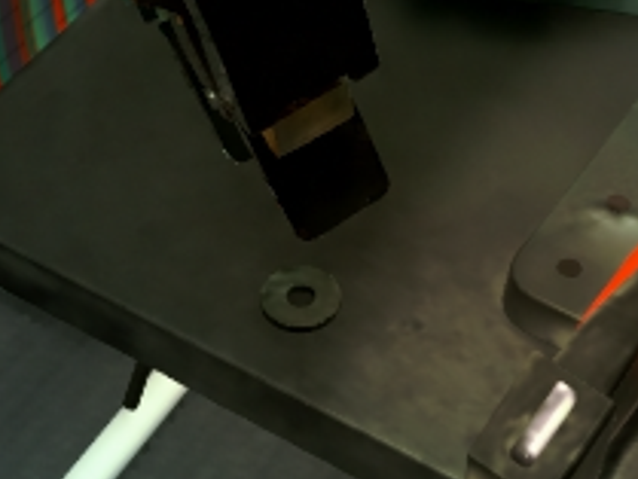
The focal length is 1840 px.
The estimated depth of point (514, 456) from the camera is 34.7 cm.
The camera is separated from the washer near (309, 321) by 42.5 cm.
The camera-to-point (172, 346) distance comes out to 43.0 cm.
